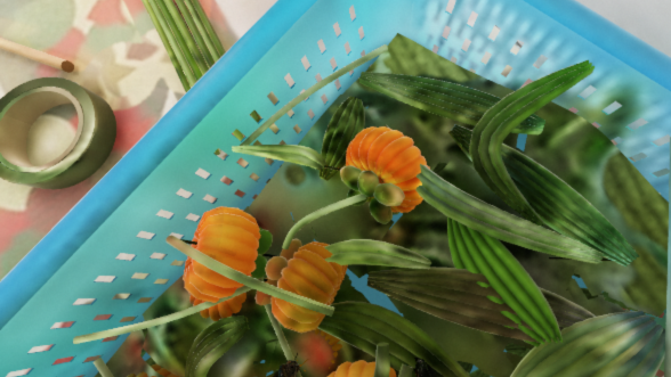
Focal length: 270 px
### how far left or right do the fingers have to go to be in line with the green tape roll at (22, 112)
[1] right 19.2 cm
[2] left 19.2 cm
[2] left 19.2 cm

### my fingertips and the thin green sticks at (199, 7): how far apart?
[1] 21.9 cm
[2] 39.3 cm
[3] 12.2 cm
[1] 21.9 cm

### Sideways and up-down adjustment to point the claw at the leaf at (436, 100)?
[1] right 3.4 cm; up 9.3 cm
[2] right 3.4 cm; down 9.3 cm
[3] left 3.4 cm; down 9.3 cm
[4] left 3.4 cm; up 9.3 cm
[1] right 3.4 cm; up 9.3 cm

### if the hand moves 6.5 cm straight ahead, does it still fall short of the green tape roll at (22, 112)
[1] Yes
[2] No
[1] Yes

